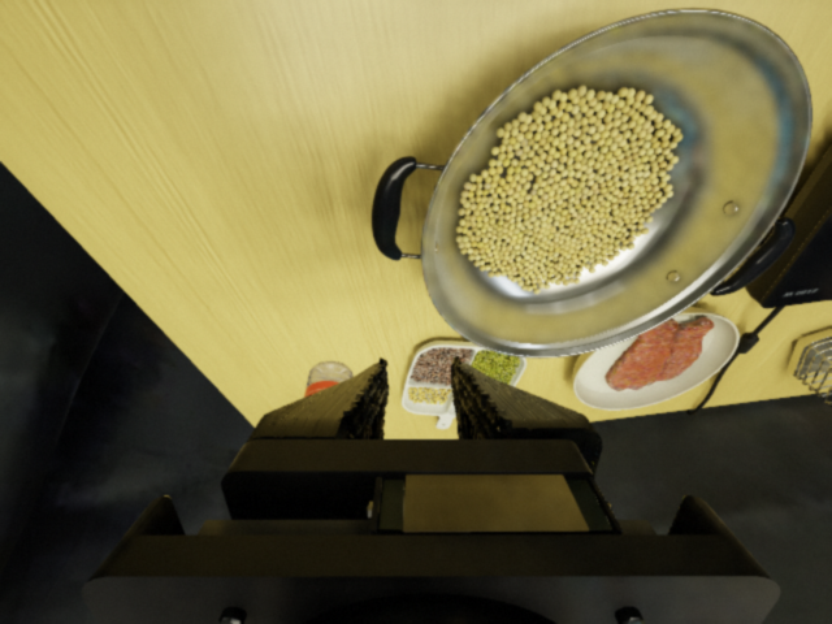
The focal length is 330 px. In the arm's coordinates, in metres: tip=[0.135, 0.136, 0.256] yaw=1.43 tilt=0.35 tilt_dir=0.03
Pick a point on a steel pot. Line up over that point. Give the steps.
Steel pot: pixel (741, 134)
Where the gripper would land: (404, 189)
Error right in the picture ≈ 0.248 m
Error up in the picture ≈ 0.054 m
Picture right, in the arm's axes = (cos(yaw), sin(yaw)) = (cos(1.43), sin(1.43)) = (0.140, 0.990)
Picture up, in the arm's axes = (-sin(yaw), cos(yaw)) = (-0.990, 0.140)
Move = error right × picture right + error up × picture up = 0.248 × (0.140, 0.990) + 0.054 × (-0.990, 0.140) = (-0.019, 0.253) m
Goal = tip + move = (0.135, 0.136) + (-0.019, 0.253) = (0.116, 0.389) m
Length of the move = √((-0.019)² + 0.253²) = 0.254 m
Lined up before moving (within 0.02 m)? 0.254 ≥ 0.02, so no
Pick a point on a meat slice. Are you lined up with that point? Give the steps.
Meat slice: pixel (651, 343)
Where the gripper would land: (404, 189)
Error right in the picture ≈ 0.327 m
Error up in the picture ≈ -0.209 m
Picture right, in the arm's axes = (cos(yaw), sin(yaw)) = (cos(1.43), sin(1.43)) = (0.140, 0.990)
Picture up, in the arm's axes = (-sin(yaw), cos(yaw)) = (-0.990, 0.140)
Move = error right × picture right + error up × picture up = 0.327 × (0.140, 0.990) + (-0.209) × (-0.990, 0.140) = (0.253, 0.294) m
Goal = tip + move = (0.135, 0.136) + (0.253, 0.294) = (0.388, 0.430) m
Length of the move = √(0.253² + 0.294²) = 0.388 m
Lined up (within 0.02 m)? 0.388 ≥ 0.02, so no
